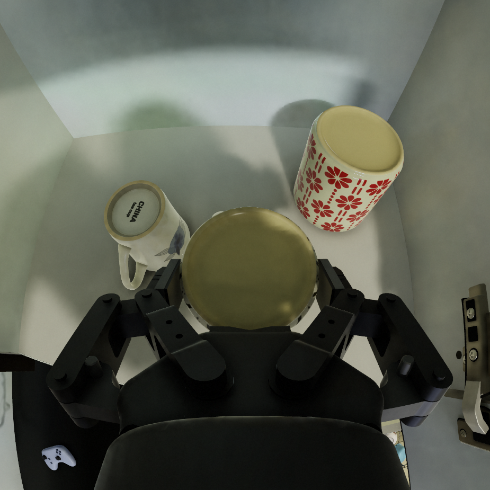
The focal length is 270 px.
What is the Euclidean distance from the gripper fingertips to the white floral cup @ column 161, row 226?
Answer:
7.4 cm.
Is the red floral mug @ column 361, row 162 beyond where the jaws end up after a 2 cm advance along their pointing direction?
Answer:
Yes.
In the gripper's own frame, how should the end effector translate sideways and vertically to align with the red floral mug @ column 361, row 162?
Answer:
Right by 8.1 cm, up by 6.5 cm.
